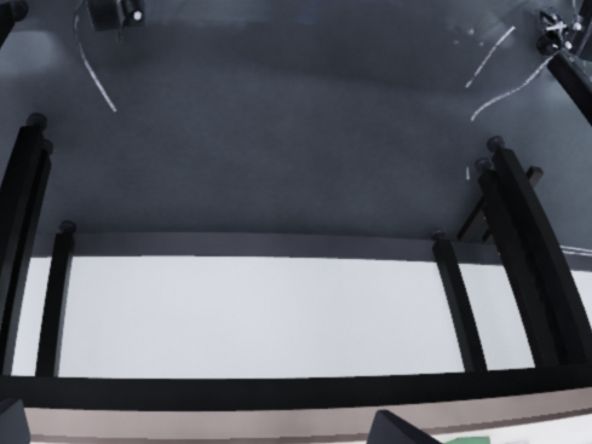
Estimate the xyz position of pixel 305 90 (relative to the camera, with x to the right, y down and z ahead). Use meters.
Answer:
(0.027, -0.288, 1.005)

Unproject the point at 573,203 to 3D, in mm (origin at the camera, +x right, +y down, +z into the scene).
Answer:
(930, -100, 1404)

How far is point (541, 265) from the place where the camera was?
0.945 m

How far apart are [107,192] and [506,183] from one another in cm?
100.9

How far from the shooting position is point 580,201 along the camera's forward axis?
139.7cm

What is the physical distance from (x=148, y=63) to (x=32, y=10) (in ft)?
0.852

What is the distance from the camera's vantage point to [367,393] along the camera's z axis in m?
0.360

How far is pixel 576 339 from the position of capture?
81.1 centimetres

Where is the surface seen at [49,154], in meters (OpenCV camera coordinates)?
(-0.571, -0.181, 1.000)

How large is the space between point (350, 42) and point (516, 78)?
1.365ft

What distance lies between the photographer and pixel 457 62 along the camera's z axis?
976mm

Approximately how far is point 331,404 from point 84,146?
920 mm

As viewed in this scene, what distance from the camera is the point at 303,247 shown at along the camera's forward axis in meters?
1.375

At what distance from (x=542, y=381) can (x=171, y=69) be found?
847mm

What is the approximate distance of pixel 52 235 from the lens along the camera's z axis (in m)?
1.245

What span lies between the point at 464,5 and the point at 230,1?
0.461 metres

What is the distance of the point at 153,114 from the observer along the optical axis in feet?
3.266

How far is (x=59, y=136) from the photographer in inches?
38.90
